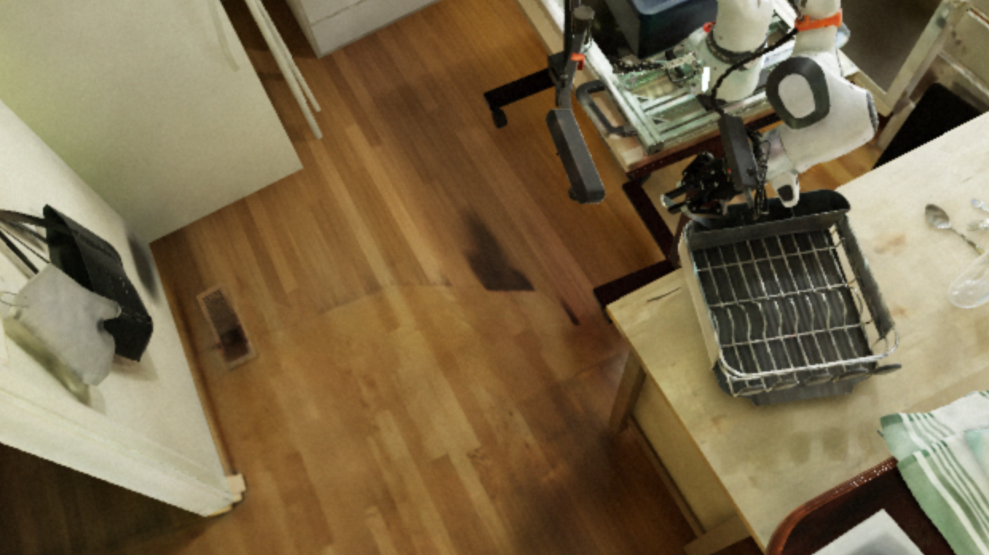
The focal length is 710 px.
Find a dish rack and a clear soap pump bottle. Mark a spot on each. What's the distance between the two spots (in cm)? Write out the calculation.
Dish rack: pixel (868, 294), depth ≈ 138.3 cm
Clear soap pump bottle: pixel (983, 271), depth ≈ 131.1 cm
Gap across the image ≈ 17.4 cm
Depth gap = 138.3 - 131.1 = 7.2 cm
Straight-line distance = √(gap across the image² + depth gap²) = √(17.4² + 7.2²) = 18.8 cm
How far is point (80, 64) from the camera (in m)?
2.199
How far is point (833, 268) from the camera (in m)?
1.457
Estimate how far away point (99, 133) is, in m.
2.426
